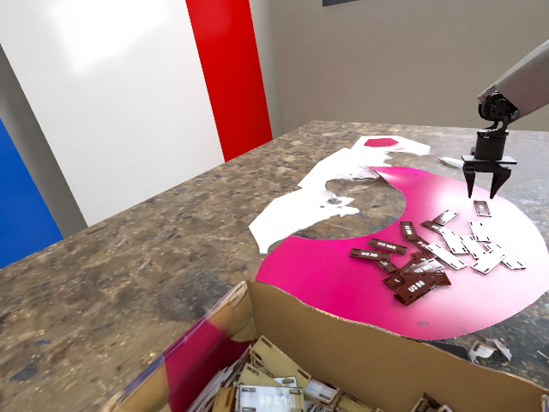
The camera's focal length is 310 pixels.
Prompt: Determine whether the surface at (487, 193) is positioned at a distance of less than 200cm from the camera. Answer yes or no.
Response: yes

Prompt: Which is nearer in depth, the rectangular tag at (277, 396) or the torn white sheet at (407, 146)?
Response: the rectangular tag

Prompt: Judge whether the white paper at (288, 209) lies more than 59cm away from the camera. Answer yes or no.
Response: yes

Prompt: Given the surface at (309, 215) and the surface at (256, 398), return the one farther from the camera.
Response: the surface at (309, 215)

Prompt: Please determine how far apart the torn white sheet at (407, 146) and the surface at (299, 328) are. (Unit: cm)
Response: 105.9cm

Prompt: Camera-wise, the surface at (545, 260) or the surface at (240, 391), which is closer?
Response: the surface at (240, 391)

